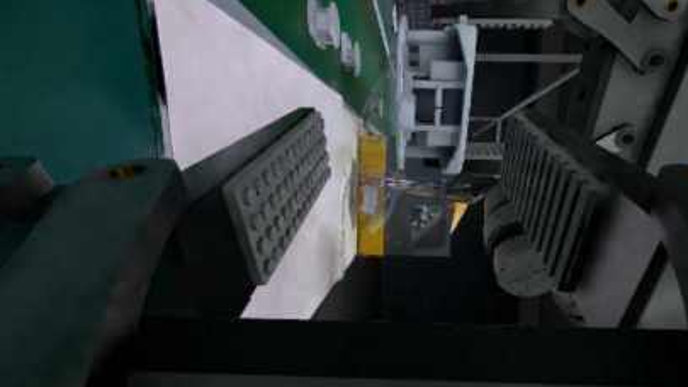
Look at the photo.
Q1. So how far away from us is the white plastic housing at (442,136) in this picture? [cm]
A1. about 13.9 cm

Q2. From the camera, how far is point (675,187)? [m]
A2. about 0.031 m

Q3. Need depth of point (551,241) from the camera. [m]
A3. about 0.057 m

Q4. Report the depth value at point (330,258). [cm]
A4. about 64.4 cm

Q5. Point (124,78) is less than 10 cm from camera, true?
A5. nope

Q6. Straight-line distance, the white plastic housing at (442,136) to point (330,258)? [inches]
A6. about 21.0 in

